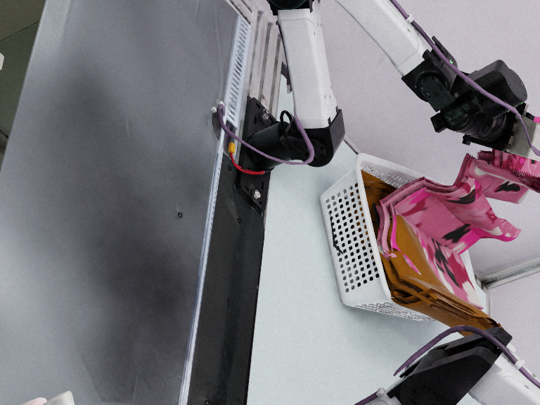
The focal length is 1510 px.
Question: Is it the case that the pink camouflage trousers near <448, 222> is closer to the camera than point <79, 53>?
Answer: No

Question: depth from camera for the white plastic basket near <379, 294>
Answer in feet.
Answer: 7.9

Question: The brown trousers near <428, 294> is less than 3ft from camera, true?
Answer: No

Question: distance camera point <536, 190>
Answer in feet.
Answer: 8.3

